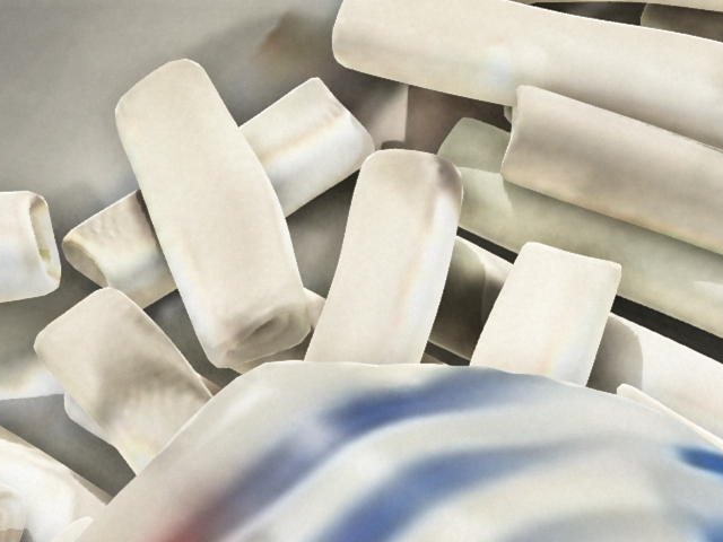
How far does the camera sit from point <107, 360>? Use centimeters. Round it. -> 48 centimeters.
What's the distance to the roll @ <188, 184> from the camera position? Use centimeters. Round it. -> 49 centimeters.
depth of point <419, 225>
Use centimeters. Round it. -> 49 centimeters.
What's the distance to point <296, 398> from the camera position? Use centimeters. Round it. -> 44 centimeters.
